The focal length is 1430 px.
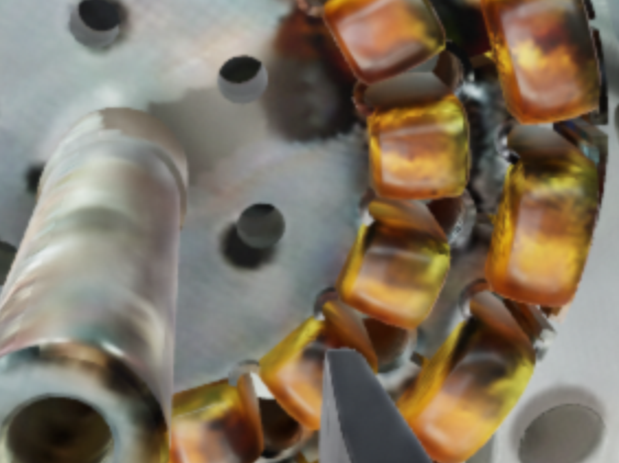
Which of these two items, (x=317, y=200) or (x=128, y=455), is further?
(x=317, y=200)

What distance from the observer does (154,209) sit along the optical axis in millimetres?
152

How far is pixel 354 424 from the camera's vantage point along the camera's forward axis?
0.119 meters

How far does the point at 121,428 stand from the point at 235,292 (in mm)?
91

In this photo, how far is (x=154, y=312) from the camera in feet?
0.404

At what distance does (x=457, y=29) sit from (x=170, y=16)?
3.8 centimetres

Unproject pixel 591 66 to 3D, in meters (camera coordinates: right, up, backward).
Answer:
(0.035, 0.021, -0.184)

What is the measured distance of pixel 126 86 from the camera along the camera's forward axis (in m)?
0.188

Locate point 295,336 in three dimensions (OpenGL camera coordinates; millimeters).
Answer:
(-2, -15, -198)

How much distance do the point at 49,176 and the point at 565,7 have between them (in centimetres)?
6.7

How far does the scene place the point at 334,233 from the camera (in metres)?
0.196

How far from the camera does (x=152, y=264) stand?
0.134 metres

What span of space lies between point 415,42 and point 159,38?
33 millimetres

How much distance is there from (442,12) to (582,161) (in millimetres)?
27

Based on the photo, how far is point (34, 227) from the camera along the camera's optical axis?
14.5cm

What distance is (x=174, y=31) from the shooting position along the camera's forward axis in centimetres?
18.7

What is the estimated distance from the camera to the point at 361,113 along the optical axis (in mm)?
192

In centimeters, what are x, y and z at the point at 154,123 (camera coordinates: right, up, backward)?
(-2.0, 1.4, -18.5)

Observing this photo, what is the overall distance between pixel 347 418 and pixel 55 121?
0.275ft
